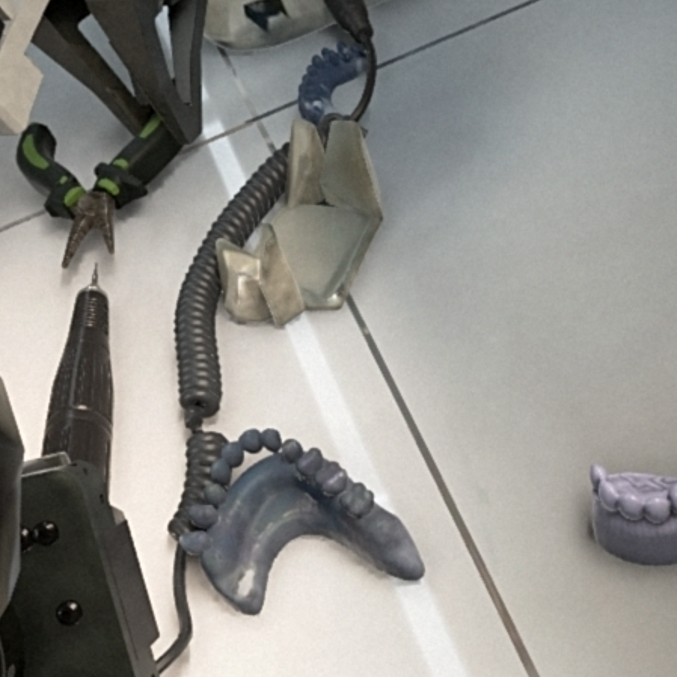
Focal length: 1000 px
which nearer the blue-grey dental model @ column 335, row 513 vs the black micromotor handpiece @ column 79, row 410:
blue-grey dental model
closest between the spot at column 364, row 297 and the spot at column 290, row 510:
spot at column 290, row 510
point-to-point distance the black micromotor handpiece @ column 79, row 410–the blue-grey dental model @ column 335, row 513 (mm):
107
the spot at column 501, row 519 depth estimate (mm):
299
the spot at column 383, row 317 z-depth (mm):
373
